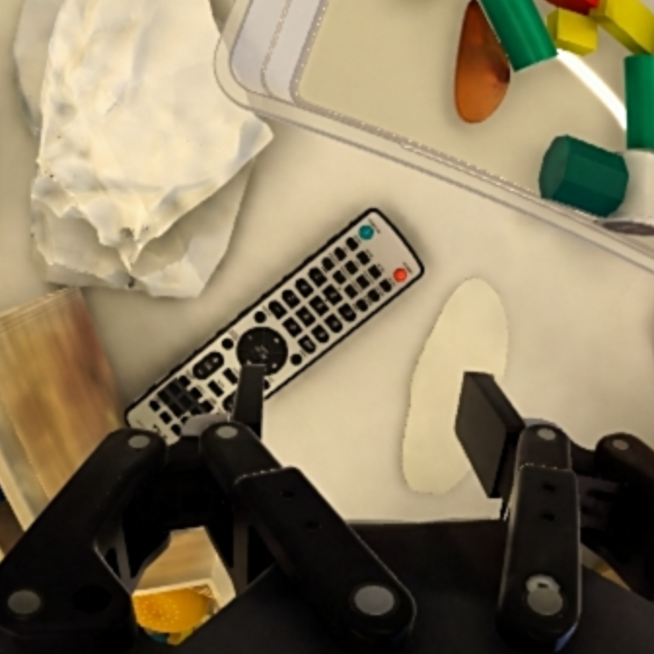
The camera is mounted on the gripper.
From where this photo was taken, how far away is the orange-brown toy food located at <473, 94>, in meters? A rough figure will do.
0.30 meters from the camera.

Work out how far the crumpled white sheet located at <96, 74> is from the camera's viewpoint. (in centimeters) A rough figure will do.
Close to 24 centimeters.

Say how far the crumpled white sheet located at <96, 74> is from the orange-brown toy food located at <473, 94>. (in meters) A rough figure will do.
0.21 meters or so.

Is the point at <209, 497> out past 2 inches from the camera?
Yes

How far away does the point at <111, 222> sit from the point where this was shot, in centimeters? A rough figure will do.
Roughly 29 centimeters from the viewpoint.

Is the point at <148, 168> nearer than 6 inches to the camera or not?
No

